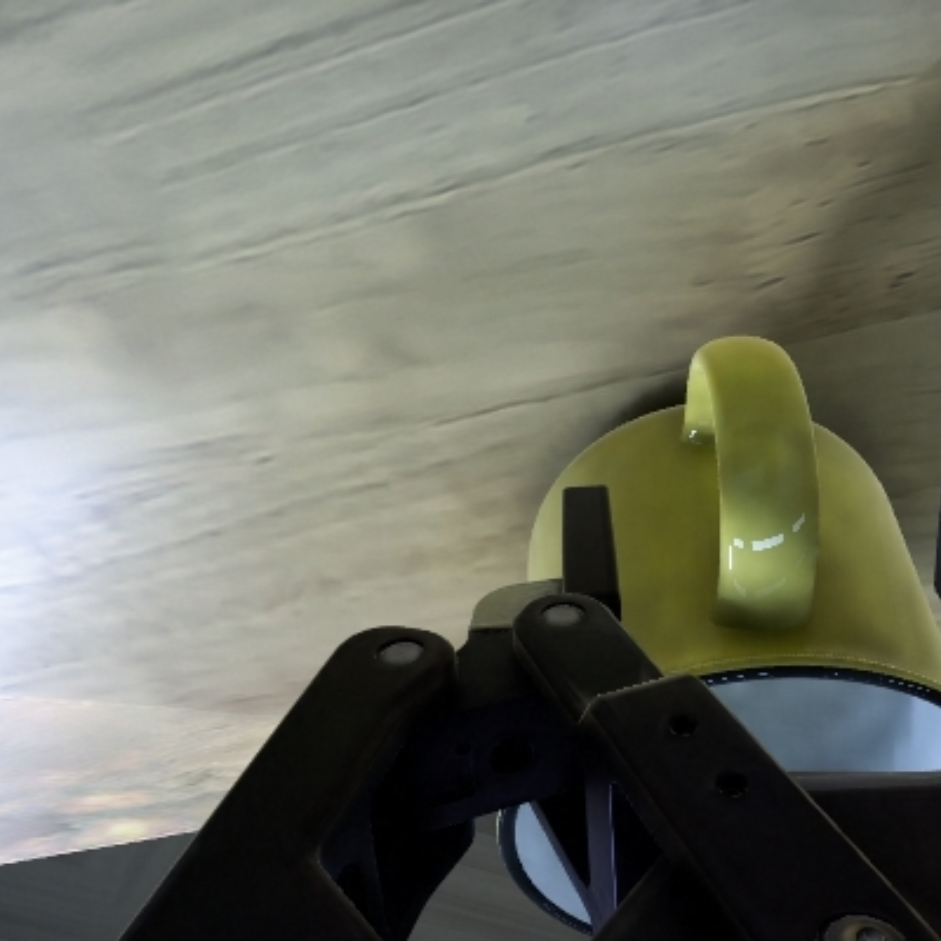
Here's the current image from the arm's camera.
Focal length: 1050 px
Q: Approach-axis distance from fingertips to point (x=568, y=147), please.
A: About 5.5 cm.
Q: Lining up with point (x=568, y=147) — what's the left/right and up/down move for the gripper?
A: 3.3 cm to the left / 5.4 cm up.
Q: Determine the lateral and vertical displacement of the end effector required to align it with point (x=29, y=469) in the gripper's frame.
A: 16.0 cm to the left / 2.2 cm down.
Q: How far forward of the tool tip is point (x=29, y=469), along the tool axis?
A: About 7.7 cm.
